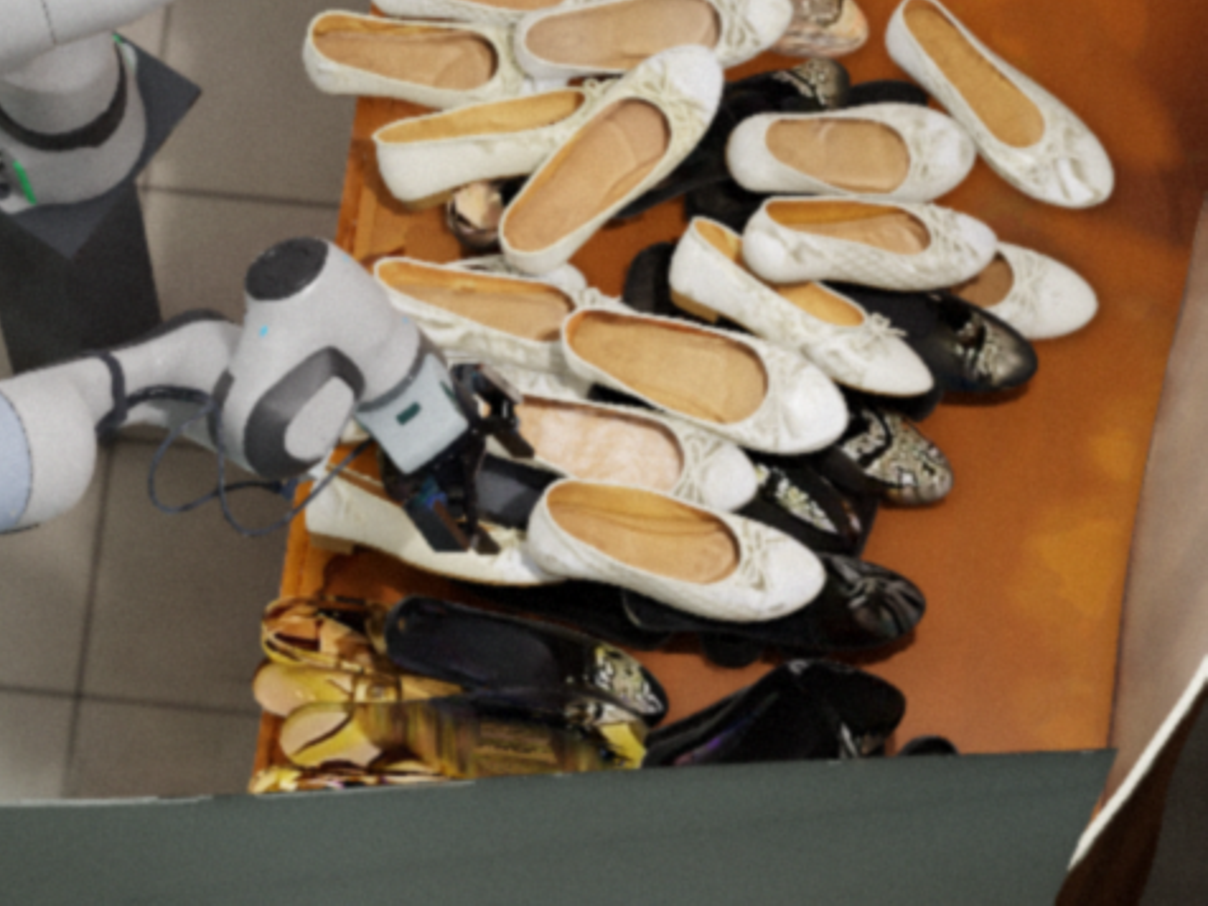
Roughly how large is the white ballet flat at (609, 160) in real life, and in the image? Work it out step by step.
True size ≈ 25.2 cm
Endpoints: (511, 259), (717, 53)
Size in pixels = √((717 - 511)² + (259 - 53)²) = 291 px
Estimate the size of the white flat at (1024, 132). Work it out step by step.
True size ≈ 24.6 cm
Endpoints: (898, 5), (1095, 203)
Size in pixels = √((1095 - 898)² + (203 - 5)²) = 279 px
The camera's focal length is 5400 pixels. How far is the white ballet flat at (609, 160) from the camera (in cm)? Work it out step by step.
Depth = focal length × true size / size in pixels = 5400 × 25.2 / 291 = 467.6 cm
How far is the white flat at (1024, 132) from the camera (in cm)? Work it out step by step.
Depth = focal length × true size / size in pixels = 5400 × 24.6 / 279 = 476.1 cm
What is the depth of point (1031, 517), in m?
4.61
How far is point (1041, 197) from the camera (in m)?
4.68
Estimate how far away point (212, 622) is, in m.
5.38
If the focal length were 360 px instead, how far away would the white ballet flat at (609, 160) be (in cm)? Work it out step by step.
Depth = focal length × true size / size in pixels = 360 × 25.2 / 291 = 31.2 cm
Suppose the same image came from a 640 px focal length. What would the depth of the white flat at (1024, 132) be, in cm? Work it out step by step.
Depth = focal length × true size / size in pixels = 640 × 24.6 / 279 = 56.4 cm
